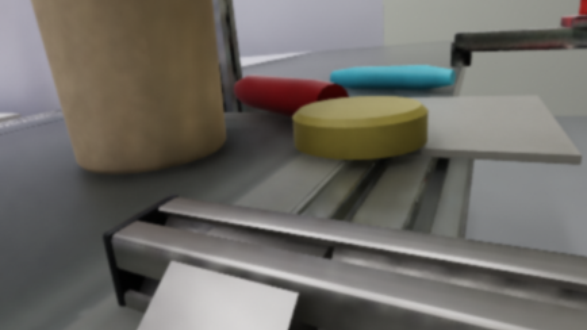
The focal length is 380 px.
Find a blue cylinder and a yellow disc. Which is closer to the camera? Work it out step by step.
Blue cylinder: pixel (371, 75), depth ~ 46.3 cm
Yellow disc: pixel (330, 121), depth ~ 21.9 cm
Compare the depths: 21.9 < 46.3
Answer: yellow disc
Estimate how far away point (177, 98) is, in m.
0.22
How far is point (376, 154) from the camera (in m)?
0.21
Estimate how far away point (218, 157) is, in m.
0.26
